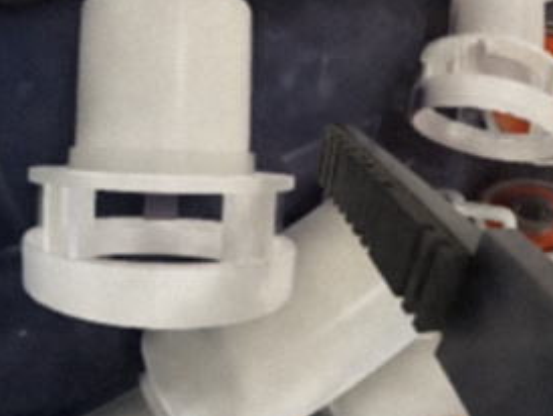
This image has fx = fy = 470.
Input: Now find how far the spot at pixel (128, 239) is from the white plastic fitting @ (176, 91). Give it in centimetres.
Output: 8.1 centimetres.
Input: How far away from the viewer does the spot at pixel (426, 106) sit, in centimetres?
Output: 20.1 centimetres.
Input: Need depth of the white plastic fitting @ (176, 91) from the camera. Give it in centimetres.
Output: 11.0 centimetres.
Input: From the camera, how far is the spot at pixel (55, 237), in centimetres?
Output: 10.5 centimetres.
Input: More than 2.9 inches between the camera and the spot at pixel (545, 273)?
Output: No.
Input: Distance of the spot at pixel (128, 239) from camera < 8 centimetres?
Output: No.
